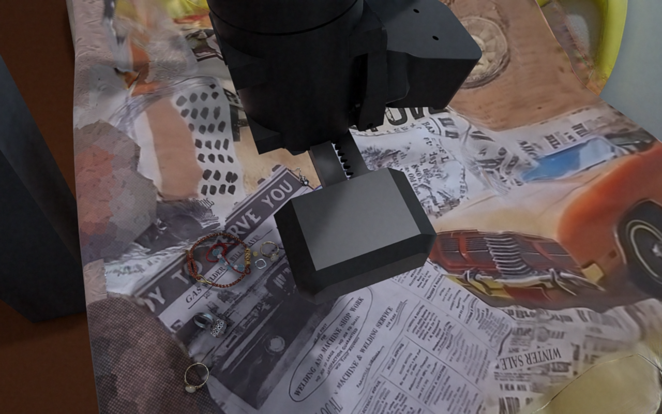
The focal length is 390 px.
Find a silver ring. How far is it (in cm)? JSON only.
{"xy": [221, 325], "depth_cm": 34.0}
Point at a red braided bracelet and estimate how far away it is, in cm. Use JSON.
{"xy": [191, 257], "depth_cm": 36.8}
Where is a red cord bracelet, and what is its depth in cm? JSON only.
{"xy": [224, 259], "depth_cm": 38.1}
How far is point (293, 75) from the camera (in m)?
0.142
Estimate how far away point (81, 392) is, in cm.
79.6
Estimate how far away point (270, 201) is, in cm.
44.8
